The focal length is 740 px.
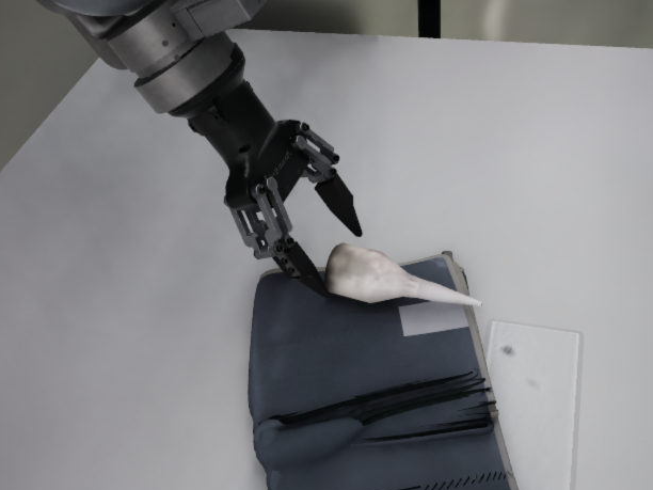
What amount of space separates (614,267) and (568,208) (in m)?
0.082

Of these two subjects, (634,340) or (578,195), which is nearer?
(634,340)

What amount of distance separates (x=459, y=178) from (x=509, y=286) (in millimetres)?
150

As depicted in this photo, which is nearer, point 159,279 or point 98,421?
point 98,421

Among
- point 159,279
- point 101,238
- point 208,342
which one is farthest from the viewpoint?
point 101,238

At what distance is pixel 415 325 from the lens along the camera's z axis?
1.962ft

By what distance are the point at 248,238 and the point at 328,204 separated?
98 millimetres

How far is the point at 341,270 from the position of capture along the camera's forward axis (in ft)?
1.971

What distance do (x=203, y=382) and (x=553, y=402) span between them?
0.918 ft

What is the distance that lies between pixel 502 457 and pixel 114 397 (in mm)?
314

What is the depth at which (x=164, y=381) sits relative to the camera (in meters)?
0.620

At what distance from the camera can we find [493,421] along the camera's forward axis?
0.542 meters

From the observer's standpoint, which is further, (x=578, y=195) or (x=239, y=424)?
(x=578, y=195)

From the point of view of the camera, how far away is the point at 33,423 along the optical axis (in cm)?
60.6

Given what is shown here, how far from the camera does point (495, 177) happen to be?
0.750m

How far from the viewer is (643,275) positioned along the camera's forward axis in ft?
2.104

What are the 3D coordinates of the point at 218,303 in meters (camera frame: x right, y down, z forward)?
(-0.098, 0.053, 0.674)

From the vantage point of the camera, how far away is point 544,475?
52.3 cm

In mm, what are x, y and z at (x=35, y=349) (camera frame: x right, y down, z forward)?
(-258, 93, 660)

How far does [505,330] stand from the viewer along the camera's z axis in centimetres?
61.4

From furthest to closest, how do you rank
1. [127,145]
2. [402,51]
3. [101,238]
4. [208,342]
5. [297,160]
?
[402,51] → [127,145] → [101,238] → [208,342] → [297,160]

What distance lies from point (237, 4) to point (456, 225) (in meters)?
0.338

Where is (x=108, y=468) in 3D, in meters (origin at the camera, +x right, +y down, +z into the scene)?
(-0.167, 0.171, 0.570)
